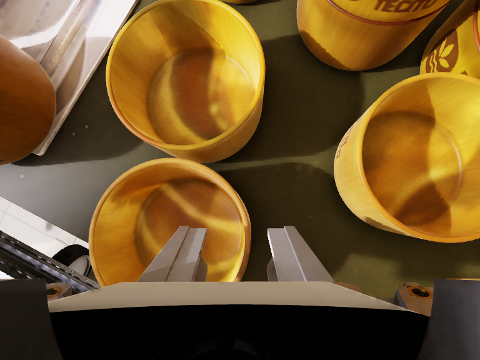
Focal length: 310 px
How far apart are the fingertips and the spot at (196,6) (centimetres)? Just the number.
13.3
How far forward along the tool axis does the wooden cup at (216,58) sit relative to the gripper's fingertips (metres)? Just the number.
0.091
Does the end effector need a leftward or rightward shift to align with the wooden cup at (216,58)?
left
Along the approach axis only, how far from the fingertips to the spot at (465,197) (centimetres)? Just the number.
4.6
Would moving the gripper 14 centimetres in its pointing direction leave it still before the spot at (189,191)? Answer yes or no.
No
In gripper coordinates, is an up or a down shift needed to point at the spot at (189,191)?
up
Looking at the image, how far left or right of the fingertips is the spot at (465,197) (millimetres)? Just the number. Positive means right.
+134
